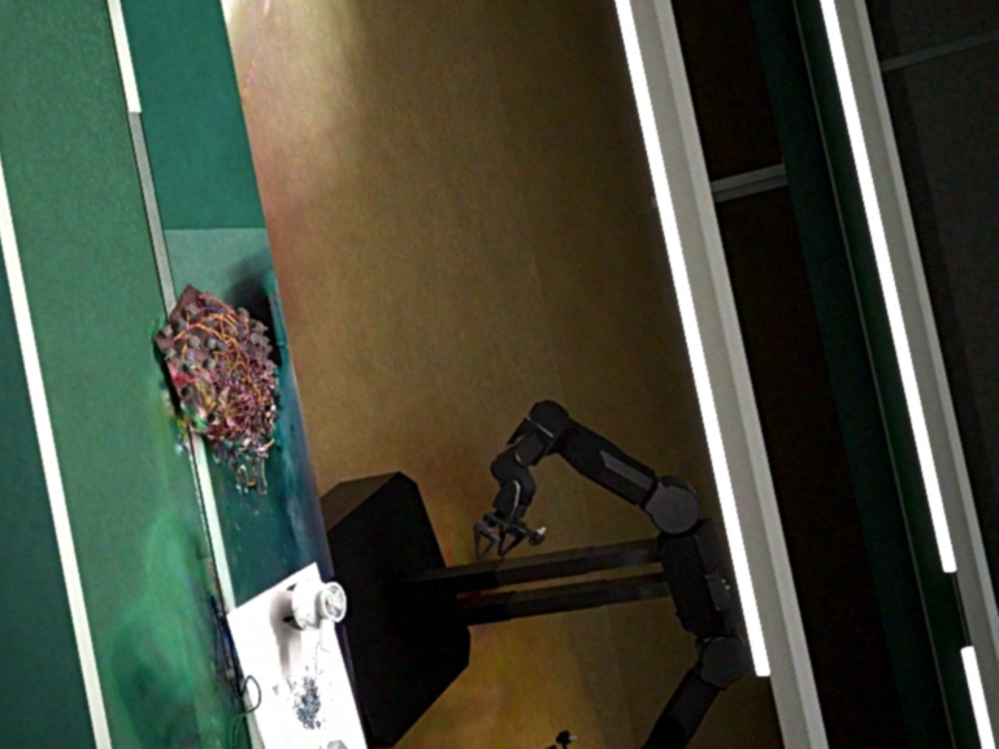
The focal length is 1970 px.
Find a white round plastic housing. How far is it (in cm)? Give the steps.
Position in the image: (326, 609)
Endpoints: (331, 582), (331, 652)
Apparent size = 652 - 582 = 70 px
Physical size ≈ 14.5 cm
Depth = focal length × physical size / apparent size = 1970 × 14.5 / 70 = 408.1 cm
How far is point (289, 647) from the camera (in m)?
4.126
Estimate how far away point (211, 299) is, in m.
4.074
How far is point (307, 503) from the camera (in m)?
4.288
